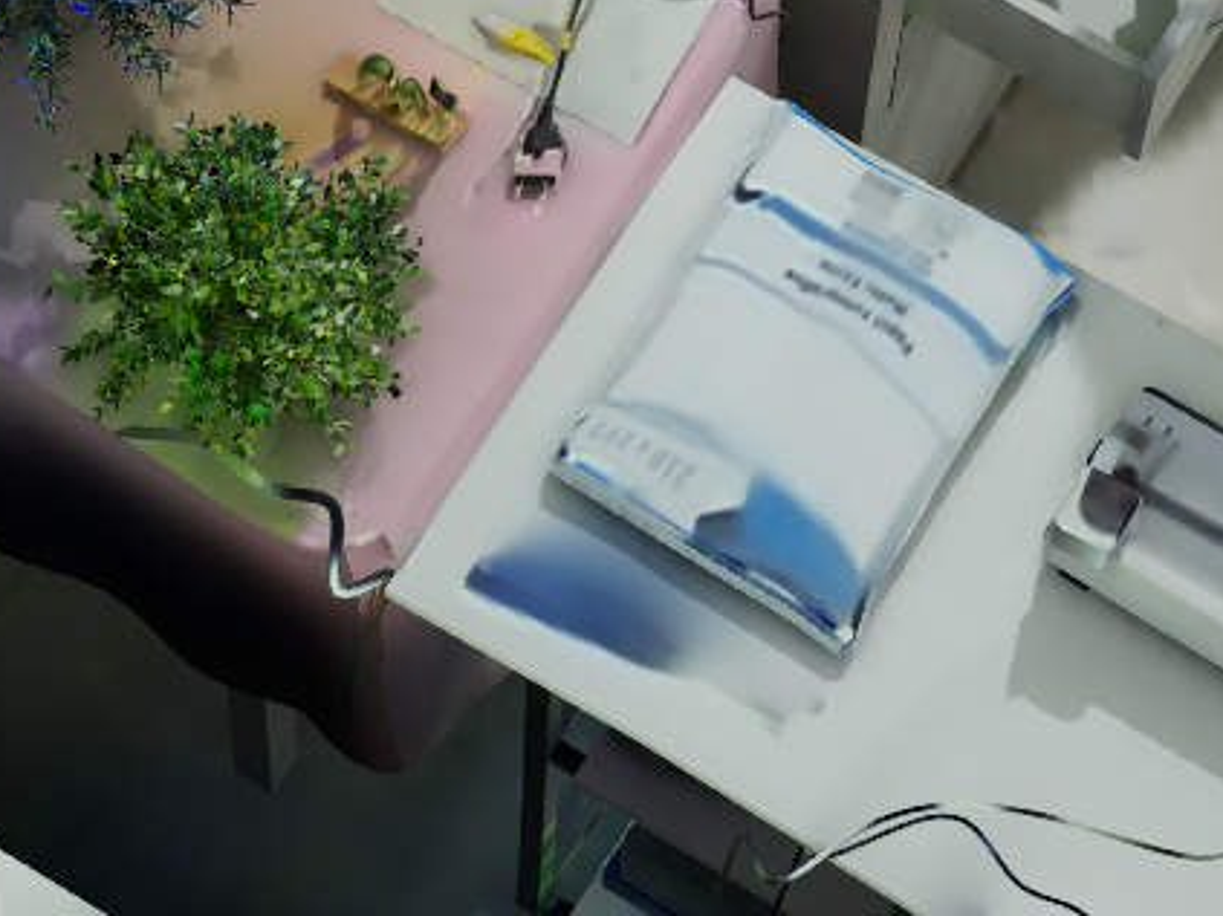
If I drew a straight line from the green artificial plant near [232, 244] to the ornament near [374, 91], how long would it be? A rough figure will do. Answer: 19 cm.
Let me know the depth of the green artificial plant near [232, 244]. A rough figure will do. Answer: 430 cm.
Determine the physical width of the white blue paper pack near [825, 414]. A rough figure will do. Answer: 23 cm.
